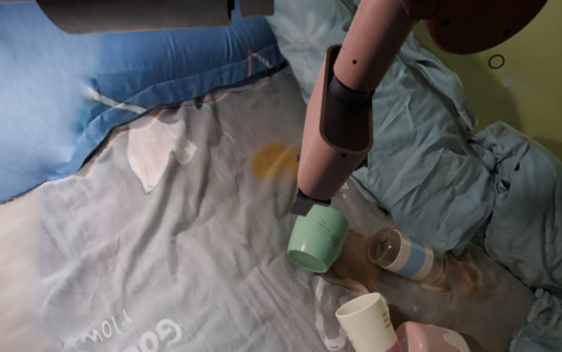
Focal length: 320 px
Q: What depth does the camera see the green mug at (317, 247) at?
A: around 20.2 inches
Q: Camera-to-clear container at (394, 245) range?
A: around 23.1 inches
Q: the depth at the surface at (470, 44)?
A: around 6.5 inches
